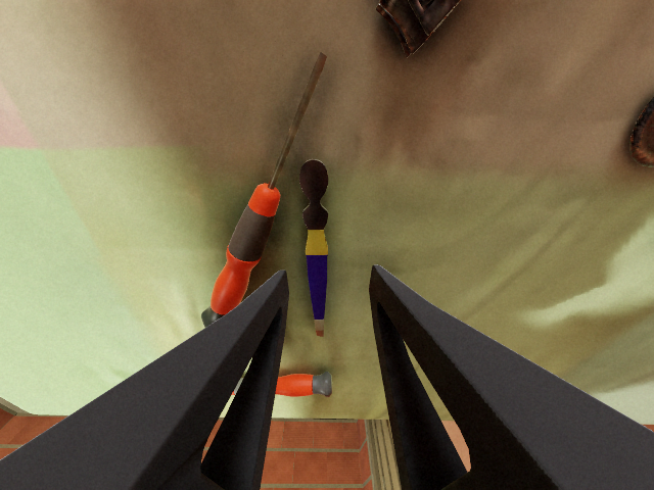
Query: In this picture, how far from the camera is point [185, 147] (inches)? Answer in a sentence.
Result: Along the camera's viewing axis, point [185, 147] is 3.1 inches out.
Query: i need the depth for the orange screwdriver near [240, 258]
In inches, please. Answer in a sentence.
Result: Along the camera's viewing axis, the orange screwdriver near [240, 258] is 3.4 inches out.
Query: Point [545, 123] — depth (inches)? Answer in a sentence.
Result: The estimated depth of point [545, 123] from the camera is 2.9 inches.
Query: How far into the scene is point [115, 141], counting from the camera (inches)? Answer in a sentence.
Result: Relative to the camera, point [115, 141] sits at a depth of 3.0 inches.
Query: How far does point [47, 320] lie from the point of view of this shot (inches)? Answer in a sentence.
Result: The z-distance from the camera to point [47, 320] is 5.2 inches.
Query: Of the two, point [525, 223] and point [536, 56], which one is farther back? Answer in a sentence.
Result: Looking at point [525, 223] and point [536, 56], the one further back is point [525, 223].
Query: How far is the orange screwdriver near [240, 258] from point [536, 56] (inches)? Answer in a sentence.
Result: A straight line from the orange screwdriver near [240, 258] to point [536, 56] would be 4.7 inches long.
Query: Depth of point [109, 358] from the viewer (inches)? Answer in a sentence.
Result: The camera depth at point [109, 358] is 6.2 inches.
